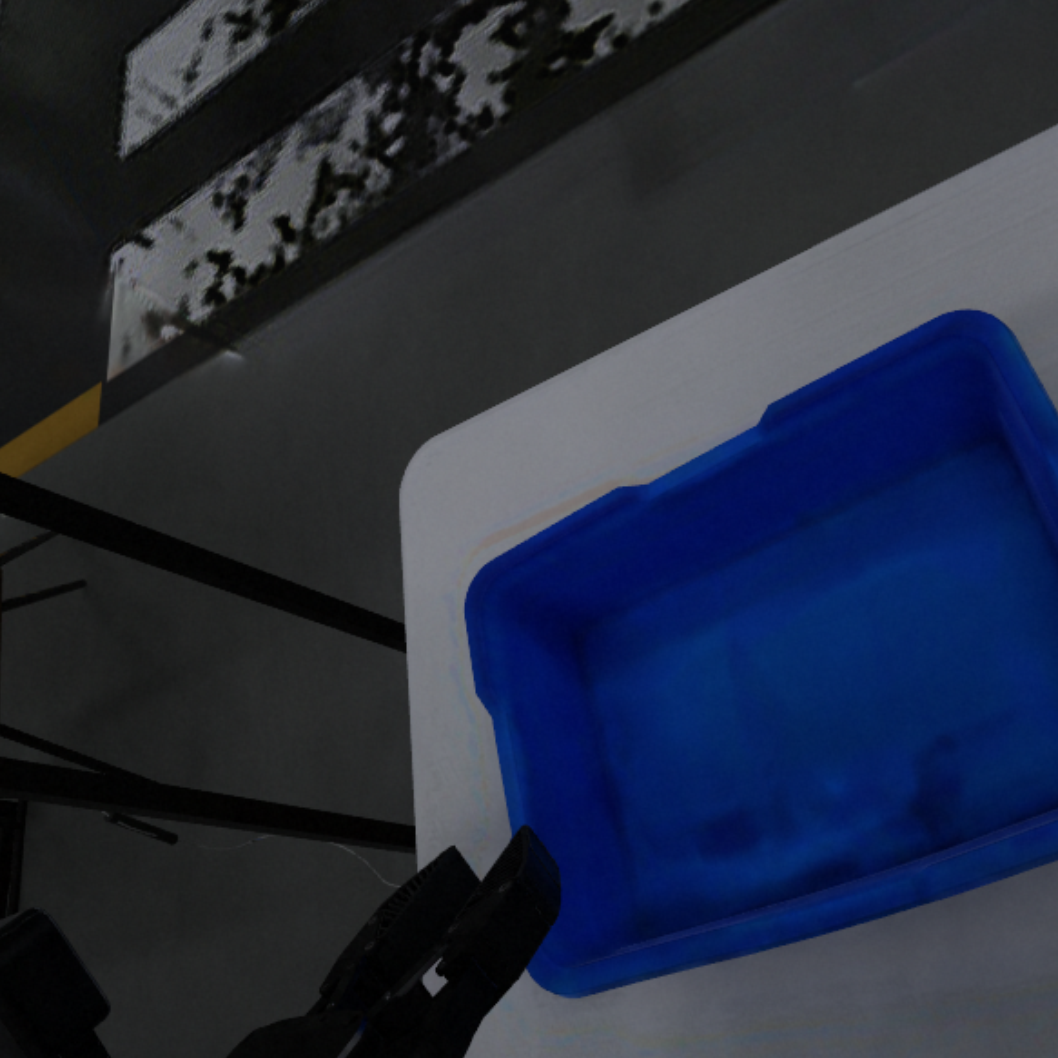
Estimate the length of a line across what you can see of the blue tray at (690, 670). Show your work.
True span: about 24.1 cm
Opposite edges: (687, 461), (900, 910)
Span in pixels = sqrt((900 - 687)^2 + (910 - 461)^2) = 497 px
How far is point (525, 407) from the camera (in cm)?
75.5
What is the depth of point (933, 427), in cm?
55.0
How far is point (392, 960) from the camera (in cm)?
46.5
